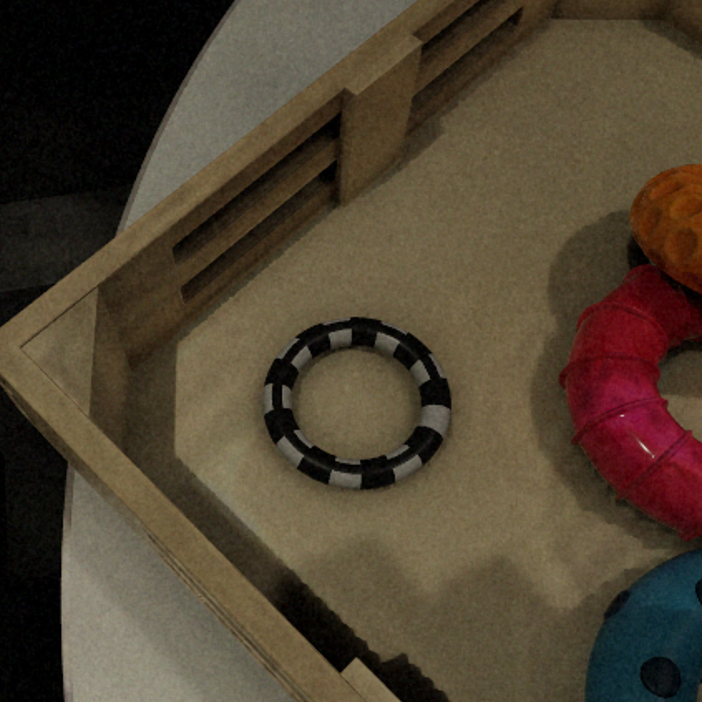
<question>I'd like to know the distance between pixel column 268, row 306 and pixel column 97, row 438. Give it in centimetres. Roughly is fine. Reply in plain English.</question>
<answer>From pixel column 268, row 306 to pixel column 97, row 438 it is 10 centimeters.</answer>
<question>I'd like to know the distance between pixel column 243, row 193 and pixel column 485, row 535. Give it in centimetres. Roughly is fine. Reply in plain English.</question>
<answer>From pixel column 243, row 193 to pixel column 485, row 535 it is 13 centimeters.</answer>
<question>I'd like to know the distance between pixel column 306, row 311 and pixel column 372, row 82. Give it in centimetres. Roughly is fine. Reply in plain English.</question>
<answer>From pixel column 306, row 311 to pixel column 372, row 82 it is 7 centimeters.</answer>
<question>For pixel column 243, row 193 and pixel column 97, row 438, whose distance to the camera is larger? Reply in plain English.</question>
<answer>Of pixel column 243, row 193 and pixel column 97, row 438, the more remote from the camera is pixel column 243, row 193.</answer>
